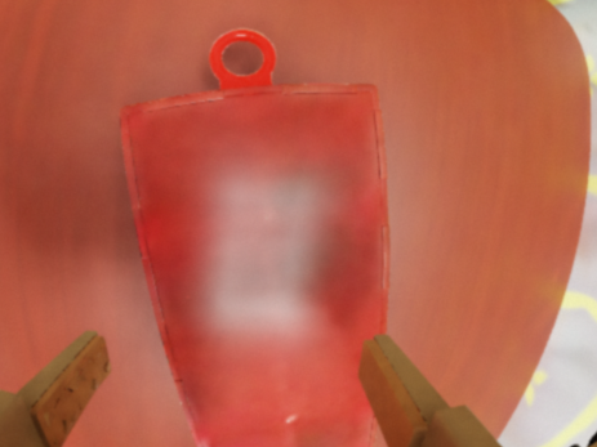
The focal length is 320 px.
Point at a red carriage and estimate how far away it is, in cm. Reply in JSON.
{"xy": [267, 228], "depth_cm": 8.7}
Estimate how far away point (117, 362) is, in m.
0.14
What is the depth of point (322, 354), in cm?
10.2
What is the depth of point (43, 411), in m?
0.05
